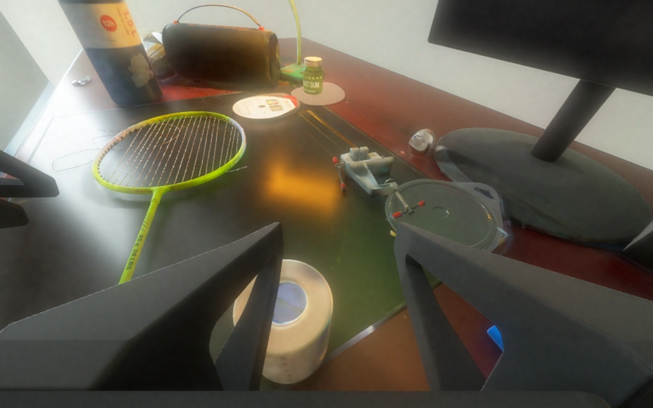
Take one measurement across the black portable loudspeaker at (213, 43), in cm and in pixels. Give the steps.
Actual size ≈ 26.3 cm
Opposite edges: (162, 38), (279, 50)
Size in pixels = √((279 - 162)² + (50 - 38)²) = 118 px
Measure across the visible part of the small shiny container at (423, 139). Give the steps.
Actual size ≈ 4.7 cm
Opposite edges: (412, 153), (431, 130)
Size in pixels = √((431 - 412)² + (153 - 130)²) = 30 px
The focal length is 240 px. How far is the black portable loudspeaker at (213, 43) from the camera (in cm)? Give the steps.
Distance = focal length · actual size / size in pixels = 240 · 26.3 / 118 = 53.5 cm
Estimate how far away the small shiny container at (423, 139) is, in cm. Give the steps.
Distance = focal length · actual size / size in pixels = 240 · 4.7 / 30 = 37.6 cm
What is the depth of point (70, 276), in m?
0.22
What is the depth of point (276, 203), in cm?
29.6
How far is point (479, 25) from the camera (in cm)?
34.5
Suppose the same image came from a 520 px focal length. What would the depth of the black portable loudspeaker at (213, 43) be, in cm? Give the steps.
Distance = focal length · actual size / size in pixels = 520 · 26.3 / 118 = 115.9 cm
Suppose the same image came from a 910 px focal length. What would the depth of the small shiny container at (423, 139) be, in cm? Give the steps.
Distance = focal length · actual size / size in pixels = 910 · 4.7 / 30 = 142.6 cm
